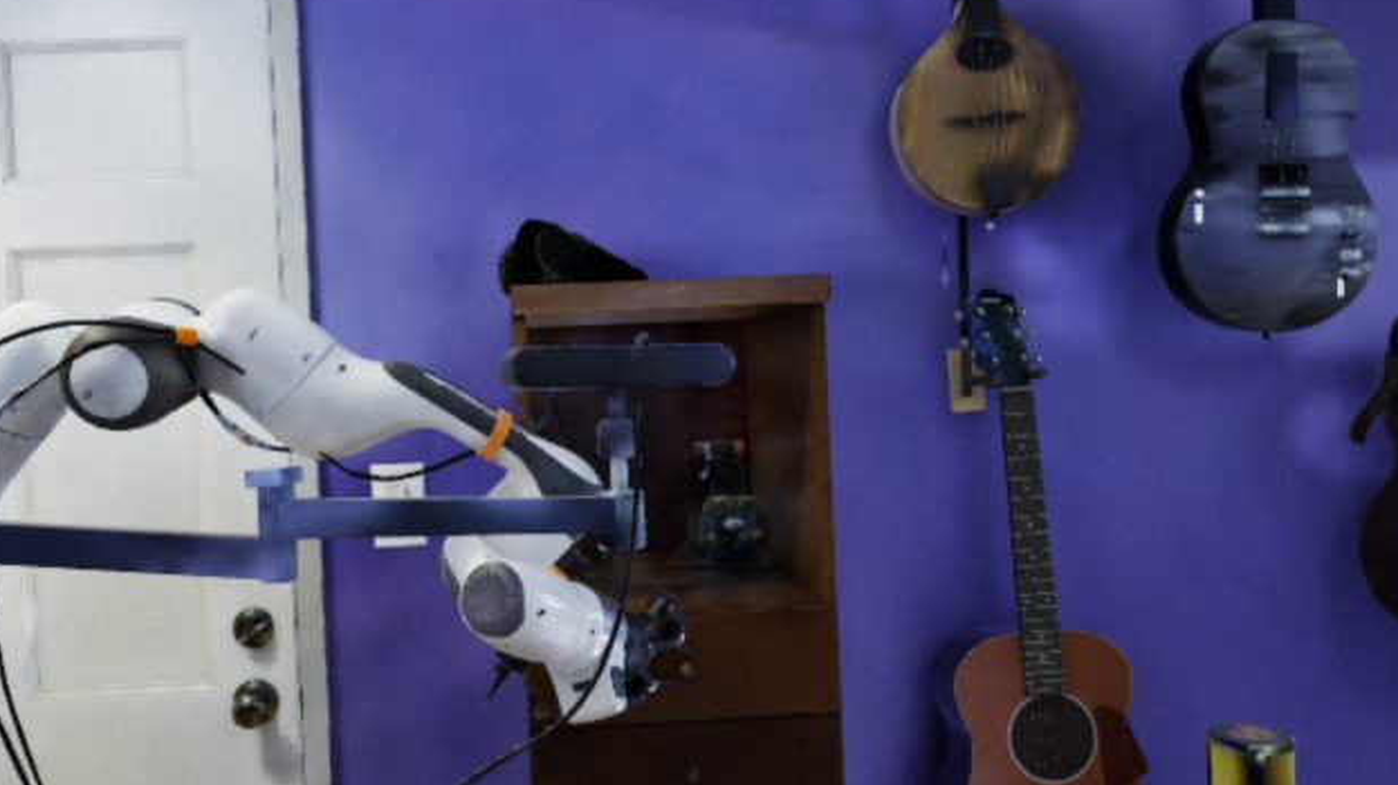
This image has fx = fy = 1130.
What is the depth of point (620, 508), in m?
0.811
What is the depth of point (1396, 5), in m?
1.789
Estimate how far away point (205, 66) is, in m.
1.710
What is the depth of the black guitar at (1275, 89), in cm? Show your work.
Physical size ≈ 25.5 cm
Edge pixels: (1183, 74), (1358, 103)
Size in pixels = √((1358 − 1183)² + (103 − 74)²) = 177 px
Distance from the camera = focal length × physical size / size in pixels = 1130 × 25.5 / 177 = 162.8 cm
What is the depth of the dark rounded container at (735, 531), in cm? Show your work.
Physical size ≈ 9.7 cm
Edge pixels: (697, 531), (769, 531)
Size in pixels = 769 − 697 = 72 px
Distance from the camera = focal length × physical size / size in pixels = 1130 × 9.7 / 72 = 152.2 cm
